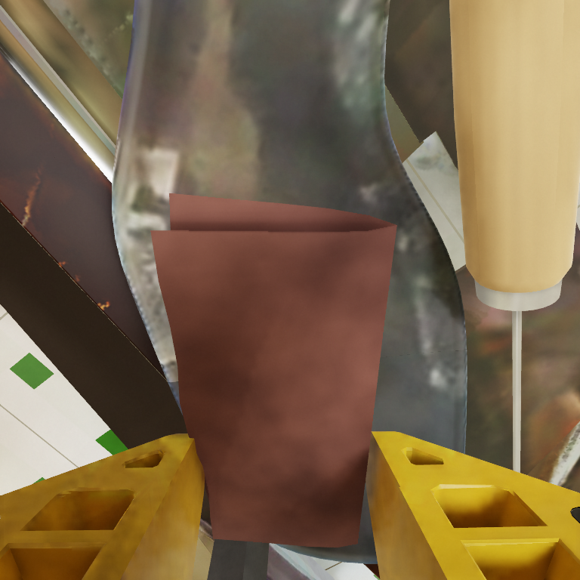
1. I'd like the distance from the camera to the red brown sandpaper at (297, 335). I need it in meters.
0.074 metres.
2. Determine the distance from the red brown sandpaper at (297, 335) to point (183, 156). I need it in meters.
Roughly 0.055 metres in a straight line.
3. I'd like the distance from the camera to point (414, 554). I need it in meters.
The camera is 0.065 metres from point (414, 554).
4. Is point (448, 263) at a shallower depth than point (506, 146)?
Nope.
